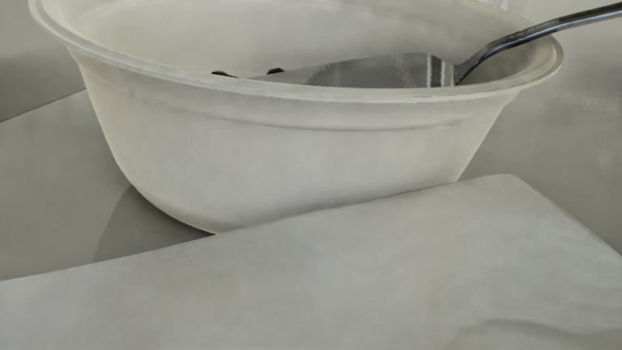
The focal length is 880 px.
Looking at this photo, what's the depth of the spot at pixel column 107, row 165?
28.4 cm.
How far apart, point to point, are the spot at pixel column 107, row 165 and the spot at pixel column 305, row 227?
9.9 cm.
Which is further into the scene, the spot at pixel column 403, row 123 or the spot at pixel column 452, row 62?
The spot at pixel column 452, row 62.
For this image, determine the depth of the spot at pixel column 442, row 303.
20.0 cm.
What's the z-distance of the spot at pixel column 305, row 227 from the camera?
21.0 cm.
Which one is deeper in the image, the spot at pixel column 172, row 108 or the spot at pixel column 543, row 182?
The spot at pixel column 543, row 182.
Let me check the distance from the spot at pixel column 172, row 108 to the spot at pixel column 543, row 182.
15.0 cm.
